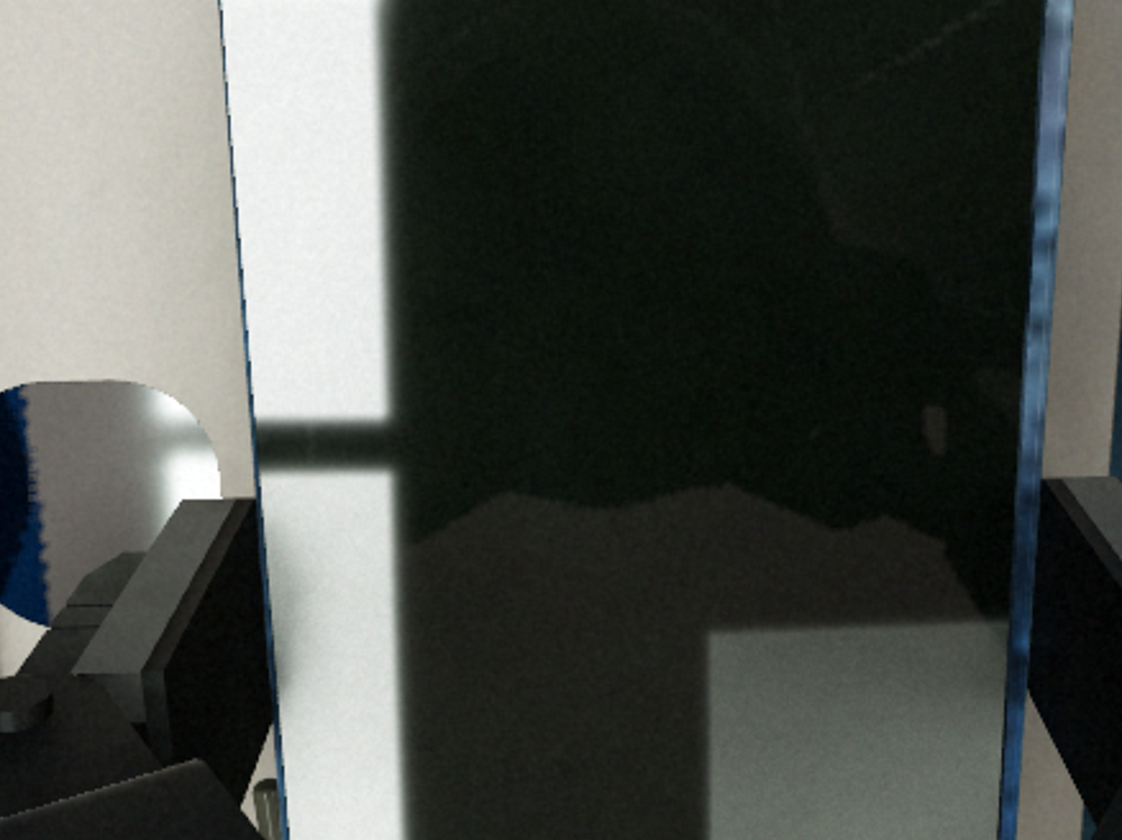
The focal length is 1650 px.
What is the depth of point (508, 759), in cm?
15.7
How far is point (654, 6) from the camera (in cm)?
13.6
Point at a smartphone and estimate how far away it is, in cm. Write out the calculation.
Position in the image: (713, 590)
Endpoints: (238, 271), (1055, 271)
Size in the image = 1055 - 238 = 817 px
Physical size ≈ 7.1 cm
Distance = focal length × physical size / size in the image = 1650 × 7.1 / 817 = 14.3 cm
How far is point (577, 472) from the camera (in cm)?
14.8
